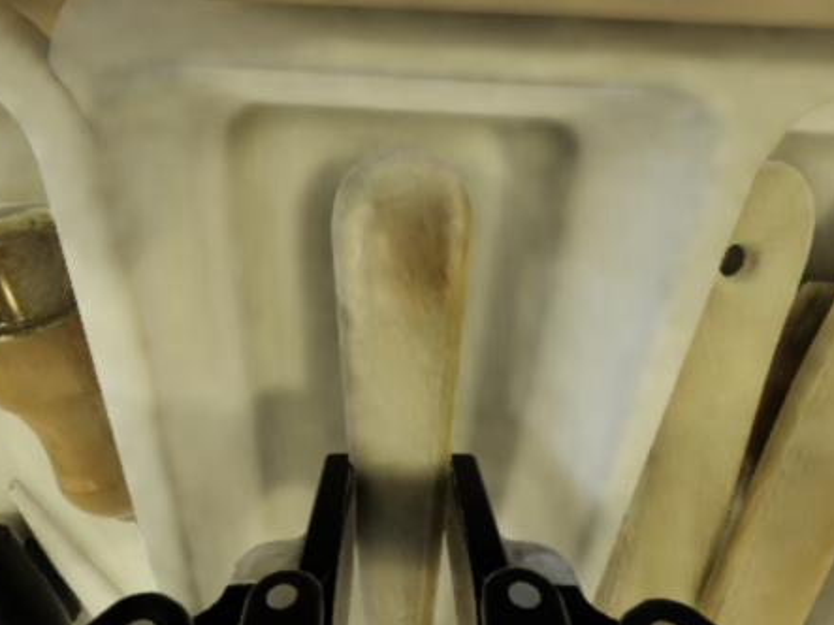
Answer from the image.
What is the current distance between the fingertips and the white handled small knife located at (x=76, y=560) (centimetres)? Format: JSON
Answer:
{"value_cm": 12.2}
